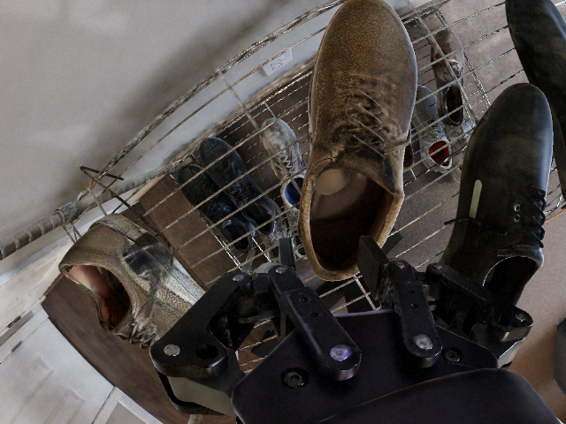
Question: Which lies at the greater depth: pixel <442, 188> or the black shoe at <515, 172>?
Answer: Pixel <442, 188>, it's more distant.

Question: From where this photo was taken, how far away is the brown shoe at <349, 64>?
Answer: 205 millimeters.

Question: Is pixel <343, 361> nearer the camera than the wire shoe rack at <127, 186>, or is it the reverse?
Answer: That would be pixel <343, 361>.

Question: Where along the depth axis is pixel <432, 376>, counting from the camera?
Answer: Around 64 millimeters.

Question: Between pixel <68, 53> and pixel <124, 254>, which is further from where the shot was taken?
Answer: Pixel <124, 254> is further away.

